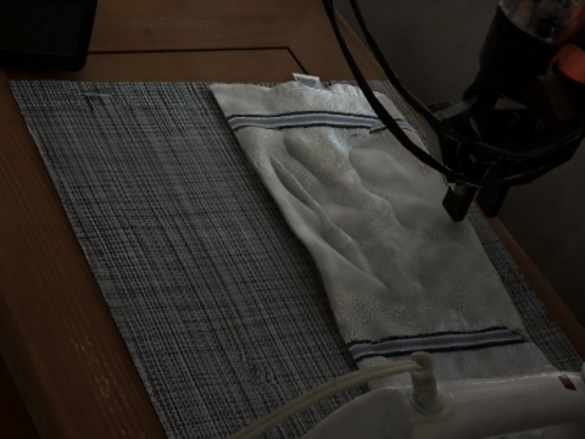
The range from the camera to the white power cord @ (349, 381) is 74.1 cm.
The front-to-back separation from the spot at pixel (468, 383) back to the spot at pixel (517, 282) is 28.6 cm.
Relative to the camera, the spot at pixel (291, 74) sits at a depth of 121.2 cm.
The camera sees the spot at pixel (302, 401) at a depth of 74.7 cm.
